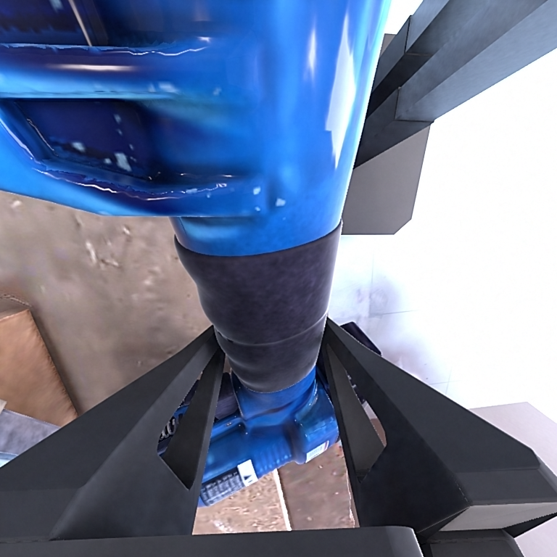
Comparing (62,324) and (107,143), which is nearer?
(107,143)

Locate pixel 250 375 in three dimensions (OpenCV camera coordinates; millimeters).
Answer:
(-13, 44, 87)

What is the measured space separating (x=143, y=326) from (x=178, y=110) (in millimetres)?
198

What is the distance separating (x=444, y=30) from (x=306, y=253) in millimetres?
495

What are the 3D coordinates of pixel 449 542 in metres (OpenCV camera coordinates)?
(0.034, 0.053, 0.038)

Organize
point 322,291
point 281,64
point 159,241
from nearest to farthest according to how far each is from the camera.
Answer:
point 281,64 < point 322,291 < point 159,241

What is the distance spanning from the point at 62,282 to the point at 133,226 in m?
0.081

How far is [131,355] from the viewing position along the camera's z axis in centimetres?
18.6

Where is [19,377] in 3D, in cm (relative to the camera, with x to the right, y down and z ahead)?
(-20.9, 8.0, 15.4)

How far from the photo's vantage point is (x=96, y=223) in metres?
0.150

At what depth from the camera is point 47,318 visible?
0.170 m

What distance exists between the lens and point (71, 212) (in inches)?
5.76

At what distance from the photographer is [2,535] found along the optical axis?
0.027 m

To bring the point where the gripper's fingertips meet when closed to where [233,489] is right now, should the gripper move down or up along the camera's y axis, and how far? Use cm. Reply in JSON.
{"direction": "down", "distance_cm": 11.3}

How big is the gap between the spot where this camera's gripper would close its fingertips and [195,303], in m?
0.099

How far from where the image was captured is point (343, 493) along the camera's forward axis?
31.5cm

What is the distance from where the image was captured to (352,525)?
345mm

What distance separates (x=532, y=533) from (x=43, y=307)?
203.0 cm

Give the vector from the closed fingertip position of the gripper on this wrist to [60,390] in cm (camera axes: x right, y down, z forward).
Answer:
(-20.7, 8.1, 7.6)

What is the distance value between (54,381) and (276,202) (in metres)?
0.276

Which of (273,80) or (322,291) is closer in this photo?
(273,80)

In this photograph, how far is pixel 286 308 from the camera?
2.37 inches

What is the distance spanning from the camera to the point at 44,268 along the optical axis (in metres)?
0.157

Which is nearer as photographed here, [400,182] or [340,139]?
[340,139]

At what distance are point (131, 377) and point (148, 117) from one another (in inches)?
9.54

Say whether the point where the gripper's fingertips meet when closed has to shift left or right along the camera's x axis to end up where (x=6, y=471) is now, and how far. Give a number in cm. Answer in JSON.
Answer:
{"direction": "left", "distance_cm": 4.4}

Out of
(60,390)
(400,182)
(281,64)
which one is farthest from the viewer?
(400,182)
